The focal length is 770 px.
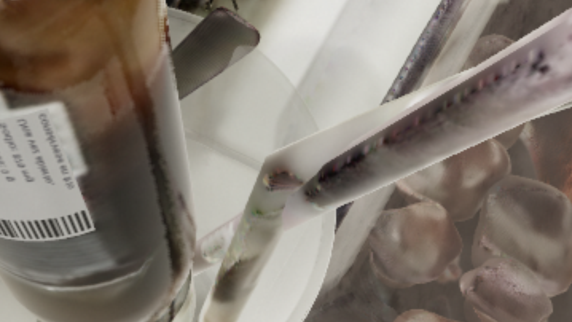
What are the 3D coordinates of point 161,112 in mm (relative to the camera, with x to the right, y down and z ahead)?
(-21, -8, 129)

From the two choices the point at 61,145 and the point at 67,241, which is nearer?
the point at 61,145

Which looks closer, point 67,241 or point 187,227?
point 67,241

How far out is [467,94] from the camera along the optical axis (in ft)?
0.320

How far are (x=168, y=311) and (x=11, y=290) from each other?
0.148 ft

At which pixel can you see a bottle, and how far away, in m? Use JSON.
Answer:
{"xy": [2, 75], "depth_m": 0.097}

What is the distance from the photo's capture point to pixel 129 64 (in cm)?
11.0

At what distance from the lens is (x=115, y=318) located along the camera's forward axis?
6.53 inches

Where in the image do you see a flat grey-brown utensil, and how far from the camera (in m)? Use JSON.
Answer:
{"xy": [203, 50], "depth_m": 0.166}

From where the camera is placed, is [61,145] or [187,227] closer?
[61,145]

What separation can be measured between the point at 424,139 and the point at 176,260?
77 millimetres

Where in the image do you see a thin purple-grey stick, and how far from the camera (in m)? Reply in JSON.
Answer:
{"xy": [537, 86], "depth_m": 0.087}

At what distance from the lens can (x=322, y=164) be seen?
0.137 meters

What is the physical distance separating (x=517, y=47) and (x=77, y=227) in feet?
0.257

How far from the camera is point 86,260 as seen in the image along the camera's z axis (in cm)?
14.2

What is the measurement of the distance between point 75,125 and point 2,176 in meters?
0.015

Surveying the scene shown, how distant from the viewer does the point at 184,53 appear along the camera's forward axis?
168 mm

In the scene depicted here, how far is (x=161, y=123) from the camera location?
130 mm

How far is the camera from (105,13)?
0.101 m

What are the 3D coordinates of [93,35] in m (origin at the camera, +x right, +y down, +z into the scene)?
(-0.026, -0.017, 0.101)
